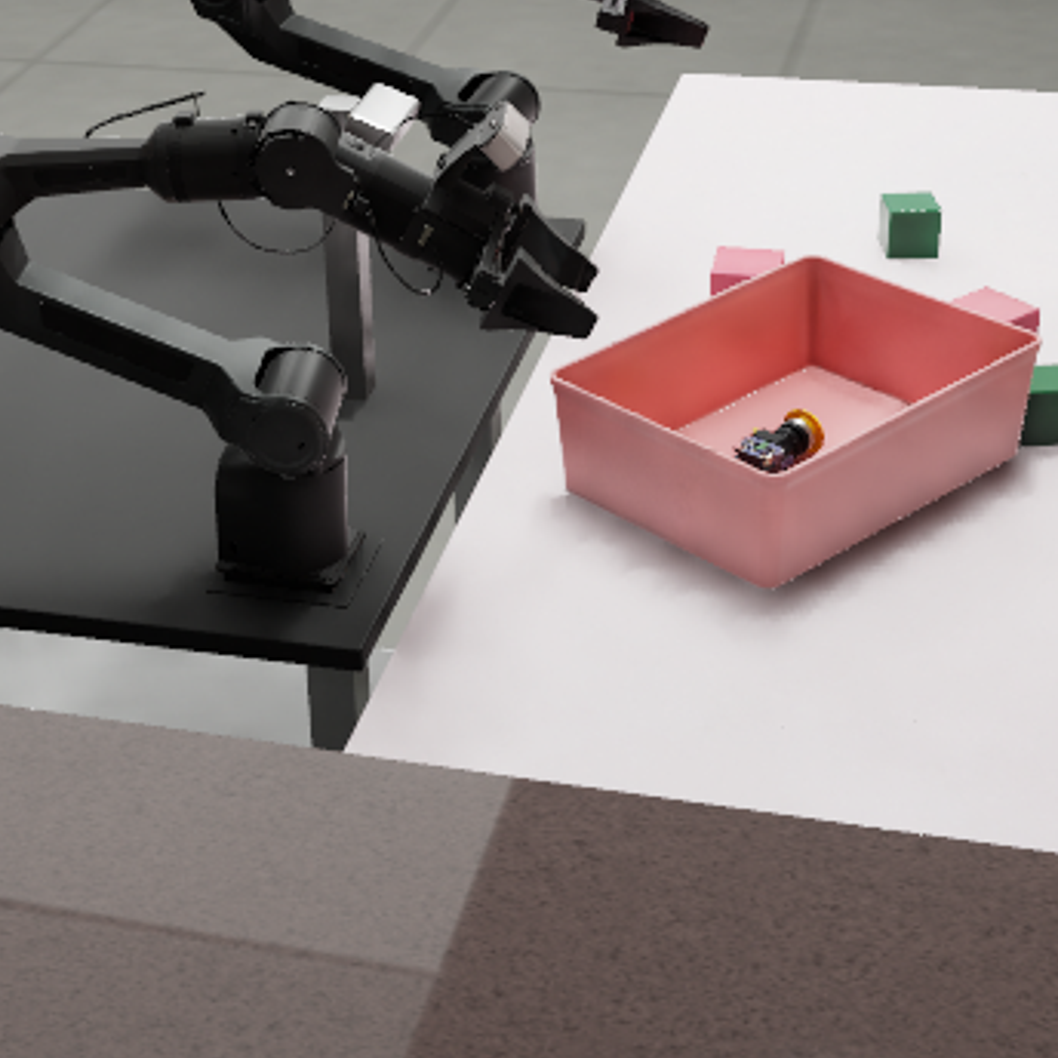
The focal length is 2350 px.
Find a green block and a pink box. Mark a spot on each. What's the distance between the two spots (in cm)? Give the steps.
Green block: at (1050, 404), depth ~ 185.1 cm
Pink box: at (668, 459), depth ~ 172.2 cm
Offset across the image ~ 31.9 cm
Depth offset = 185.1 - 172.2 = 12.9 cm
Straight-line distance = sqrt(offset across the image**2 + depth offset**2) = sqrt(31.9**2 + 12.9**2) = 34.4 cm
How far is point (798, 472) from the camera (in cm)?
165.0
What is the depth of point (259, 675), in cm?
244.2
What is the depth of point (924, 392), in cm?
191.6
